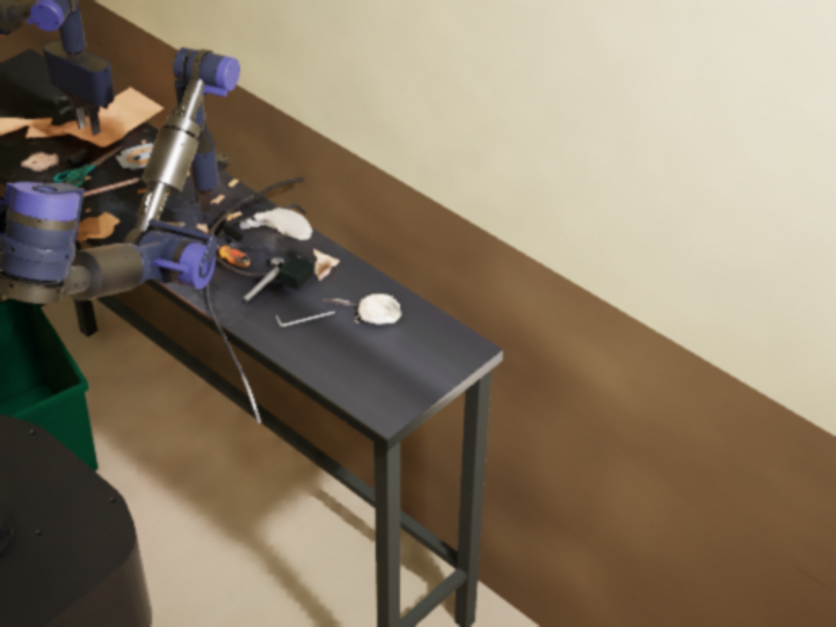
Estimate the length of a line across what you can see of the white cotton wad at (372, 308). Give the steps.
Physical size ≈ 7.9 cm
Endpoints: (357, 308), (400, 308)
Size in the image = 400 - 357 = 43 px
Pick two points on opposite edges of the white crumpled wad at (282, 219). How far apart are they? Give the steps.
Physical size ≈ 9.7 cm
Endpoints: (267, 212), (309, 233)
Size in the image = √((309 - 267)² + (233 - 212)²) = 47 px
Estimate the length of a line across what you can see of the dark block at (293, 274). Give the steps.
Physical size ≈ 6.2 cm
Endpoints: (285, 283), (307, 261)
Size in the image = √((307 - 285)² + (283 - 261)²) = 31 px
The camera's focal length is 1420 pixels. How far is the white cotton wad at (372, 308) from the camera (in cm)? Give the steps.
Depth = focal length × physical size / size in the image = 1420 × 7.9 / 43 = 260.9 cm
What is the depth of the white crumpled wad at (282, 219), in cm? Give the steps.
Depth = focal length × physical size / size in the image = 1420 × 9.7 / 47 = 293.1 cm
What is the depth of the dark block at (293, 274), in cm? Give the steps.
Depth = focal length × physical size / size in the image = 1420 × 6.2 / 31 = 284.0 cm
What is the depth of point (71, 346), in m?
3.884
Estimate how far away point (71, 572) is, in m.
2.846
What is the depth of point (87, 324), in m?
3.883
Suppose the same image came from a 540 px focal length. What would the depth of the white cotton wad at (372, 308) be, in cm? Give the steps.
Depth = focal length × physical size / size in the image = 540 × 7.9 / 43 = 99.2 cm
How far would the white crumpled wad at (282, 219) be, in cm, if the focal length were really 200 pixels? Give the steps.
Depth = focal length × physical size / size in the image = 200 × 9.7 / 47 = 41.3 cm
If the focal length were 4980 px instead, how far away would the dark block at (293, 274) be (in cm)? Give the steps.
Depth = focal length × physical size / size in the image = 4980 × 6.2 / 31 = 996.0 cm
